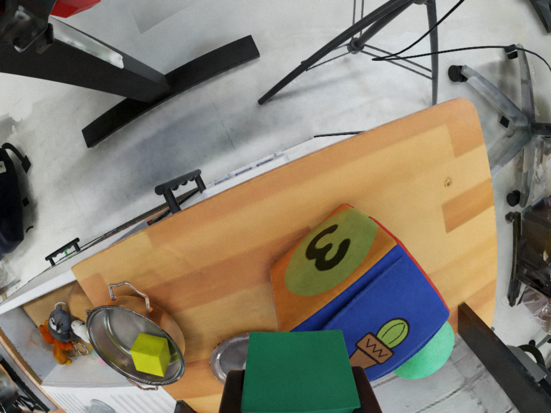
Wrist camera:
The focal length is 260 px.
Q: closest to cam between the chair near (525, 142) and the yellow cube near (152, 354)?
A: the yellow cube
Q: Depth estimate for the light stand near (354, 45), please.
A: 54.5 cm, roughly.
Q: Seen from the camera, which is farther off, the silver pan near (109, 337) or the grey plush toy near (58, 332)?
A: It's the grey plush toy.
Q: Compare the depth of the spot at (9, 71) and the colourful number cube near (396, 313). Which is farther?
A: The spot at (9, 71) is the farther one.
